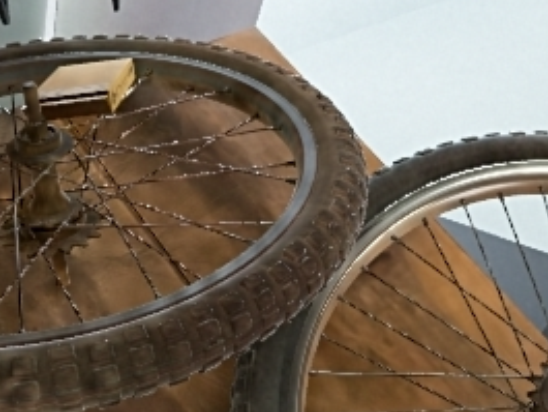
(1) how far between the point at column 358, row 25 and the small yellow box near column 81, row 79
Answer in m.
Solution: 1.48 m
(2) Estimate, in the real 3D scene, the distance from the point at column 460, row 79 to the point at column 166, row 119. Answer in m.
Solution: 1.36 m
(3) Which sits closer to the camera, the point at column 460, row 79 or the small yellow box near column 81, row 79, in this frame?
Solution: The small yellow box near column 81, row 79
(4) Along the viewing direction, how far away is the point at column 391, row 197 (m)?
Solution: 0.88 m
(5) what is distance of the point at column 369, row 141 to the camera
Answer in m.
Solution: 2.10 m
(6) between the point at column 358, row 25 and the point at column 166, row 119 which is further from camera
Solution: The point at column 358, row 25
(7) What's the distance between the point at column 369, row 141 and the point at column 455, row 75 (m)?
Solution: 0.32 m
